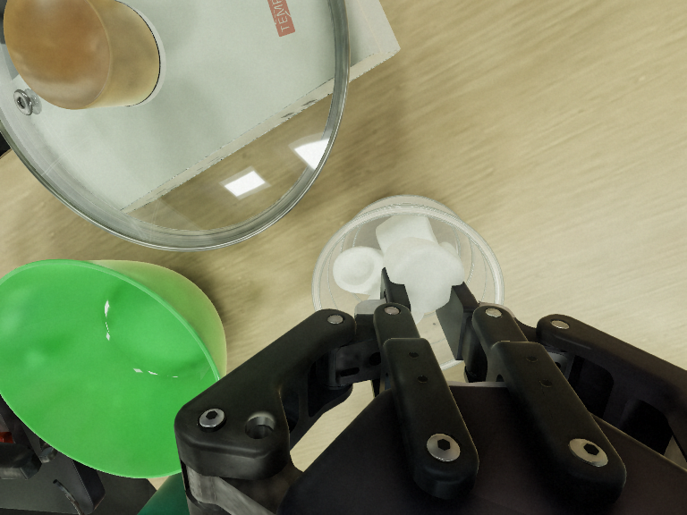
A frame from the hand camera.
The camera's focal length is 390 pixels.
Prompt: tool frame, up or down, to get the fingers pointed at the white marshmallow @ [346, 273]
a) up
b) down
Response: b)

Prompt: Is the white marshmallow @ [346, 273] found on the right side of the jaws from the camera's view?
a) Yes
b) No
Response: b)

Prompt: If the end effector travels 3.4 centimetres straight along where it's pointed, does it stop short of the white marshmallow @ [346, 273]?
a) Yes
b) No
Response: a)

